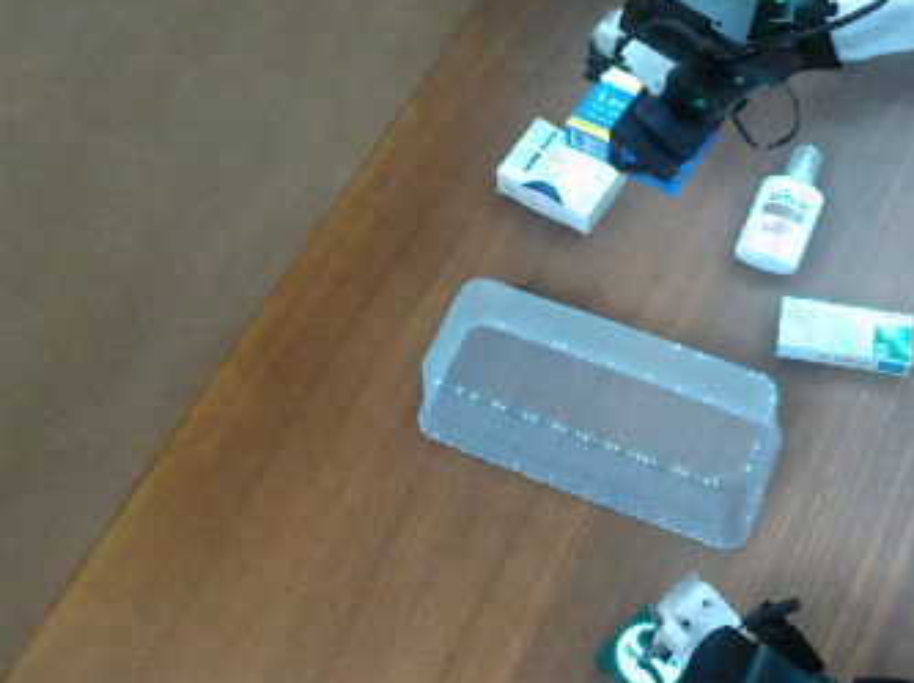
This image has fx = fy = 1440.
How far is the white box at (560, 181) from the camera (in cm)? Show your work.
Actual span: about 11.2 cm
Opposite edges: (513, 149), (603, 211)
Apparent span = sqrt((603 - 513)^2 + (211 - 149)^2) = 109 px
Distance = focal length * actual span / apparent span = 1440 * 11.2 / 109 = 148.0 cm
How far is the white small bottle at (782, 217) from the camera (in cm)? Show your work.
Actual span: about 9.9 cm
Opposite edges: (762, 268), (798, 178)
Apparent span = sqrt((798 - 762)^2 + (268 - 178)^2) = 97 px
Distance = focal length * actual span / apparent span = 1440 * 9.9 / 97 = 147.0 cm
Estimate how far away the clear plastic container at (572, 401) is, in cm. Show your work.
Actual span: about 31.4 cm
Opposite edges: (428, 349), (771, 472)
Apparent span = sqrt((771 - 428)^2 + (472 - 349)^2) = 364 px
Distance = focal length * actual span / apparent span = 1440 * 31.4 / 364 = 124.2 cm
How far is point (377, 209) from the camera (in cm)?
146.6
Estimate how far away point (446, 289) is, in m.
1.405
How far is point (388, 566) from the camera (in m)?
1.240
